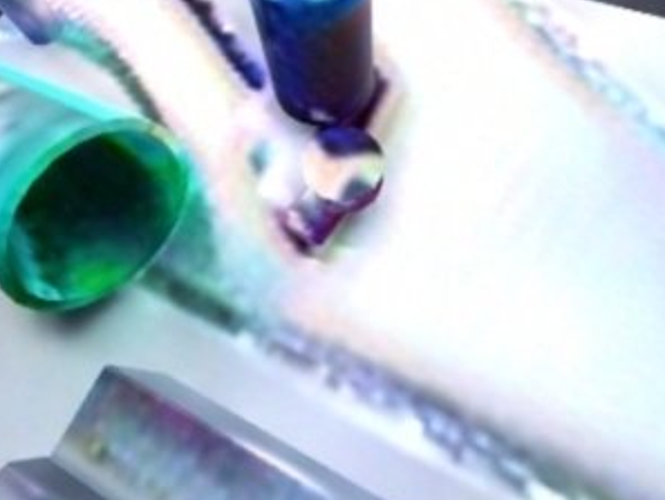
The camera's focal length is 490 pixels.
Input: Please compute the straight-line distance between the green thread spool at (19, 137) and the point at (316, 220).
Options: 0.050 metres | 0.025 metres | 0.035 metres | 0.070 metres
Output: 0.070 metres
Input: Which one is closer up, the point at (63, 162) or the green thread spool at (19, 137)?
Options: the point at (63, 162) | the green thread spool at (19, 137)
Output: the green thread spool at (19, 137)
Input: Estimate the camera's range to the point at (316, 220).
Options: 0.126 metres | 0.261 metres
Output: 0.126 metres
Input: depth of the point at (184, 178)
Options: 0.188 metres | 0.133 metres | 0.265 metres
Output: 0.133 metres
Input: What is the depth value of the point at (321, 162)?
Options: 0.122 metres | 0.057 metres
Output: 0.122 metres
